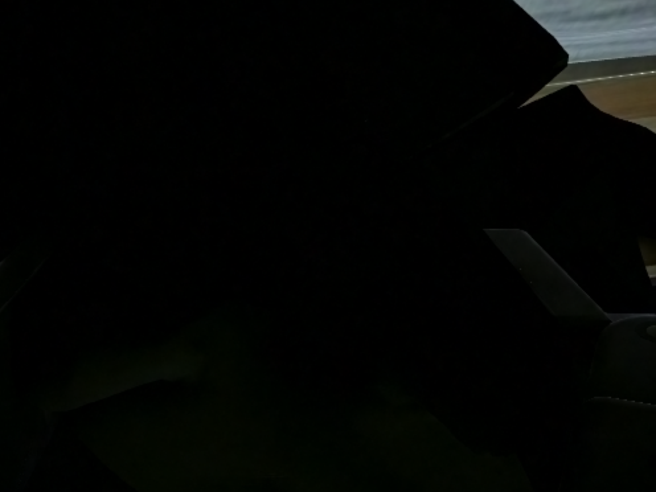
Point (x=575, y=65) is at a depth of 0.533 meters.
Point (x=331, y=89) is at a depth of 0.137 meters.
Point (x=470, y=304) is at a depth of 0.104 meters.
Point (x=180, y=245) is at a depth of 0.114 meters.
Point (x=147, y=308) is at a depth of 0.101 meters.
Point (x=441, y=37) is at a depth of 0.242 meters.
